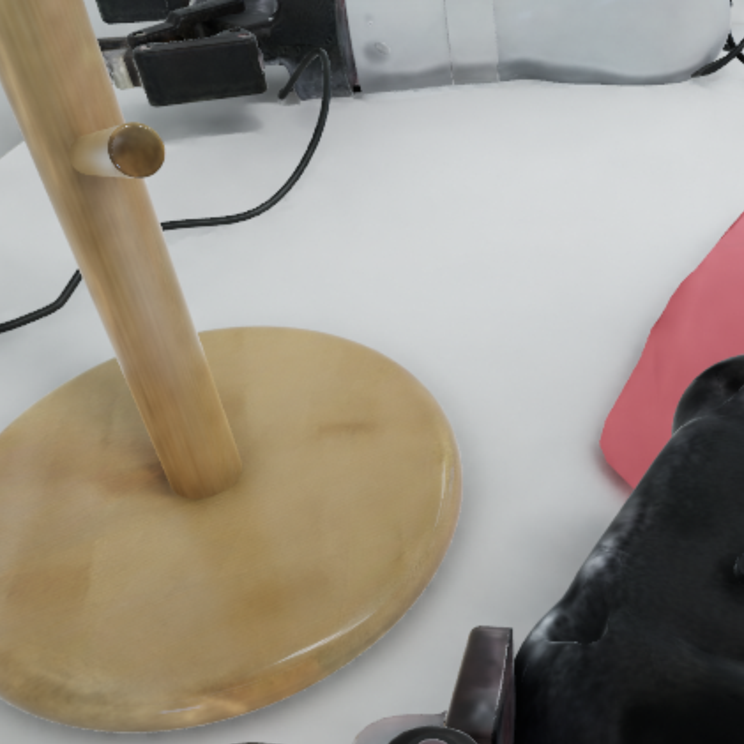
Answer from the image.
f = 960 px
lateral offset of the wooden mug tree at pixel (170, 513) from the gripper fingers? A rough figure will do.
left by 0.15m

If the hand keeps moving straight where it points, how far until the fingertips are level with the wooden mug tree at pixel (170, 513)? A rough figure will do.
around 0.12m

